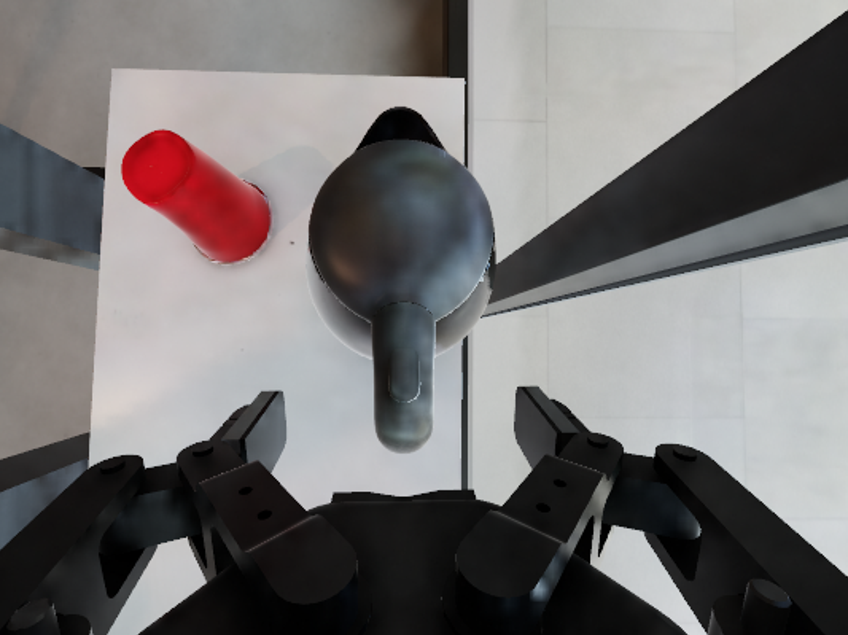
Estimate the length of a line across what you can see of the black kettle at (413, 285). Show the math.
True size ≈ 12.9 cm
Opposite edges: (307, 240), (481, 314)
Size in the image = √((481 - 307)² + (314 - 240)²) = 189 px
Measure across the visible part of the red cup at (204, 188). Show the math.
True size ≈ 7.0 cm
Opposite edges: (174, 224), (224, 166)
Size in the image = √((224 - 174)² + (224 - 166)²) = 77 px
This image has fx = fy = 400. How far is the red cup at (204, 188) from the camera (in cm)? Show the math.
Depth = focal length · true size / size in the image = 400 · 7.0 / 77 = 36.4 cm
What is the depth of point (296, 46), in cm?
120.8
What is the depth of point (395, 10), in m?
1.221
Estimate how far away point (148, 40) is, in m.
1.198
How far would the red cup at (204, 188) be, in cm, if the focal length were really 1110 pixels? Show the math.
Depth = focal length · true size / size in the image = 1110 · 7.0 / 77 = 100.9 cm
